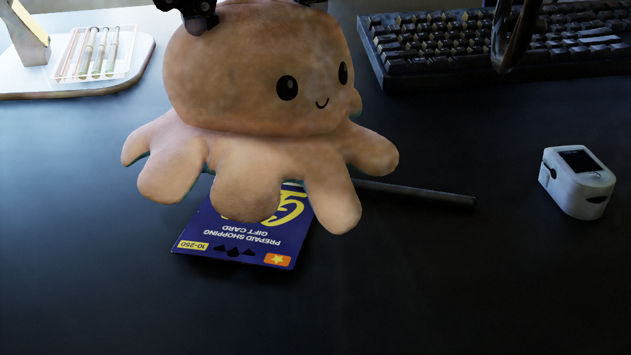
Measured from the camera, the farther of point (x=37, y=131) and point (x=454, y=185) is point (x=37, y=131).
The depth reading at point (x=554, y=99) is 60.7 cm.
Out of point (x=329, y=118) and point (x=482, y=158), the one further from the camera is point (x=482, y=158).
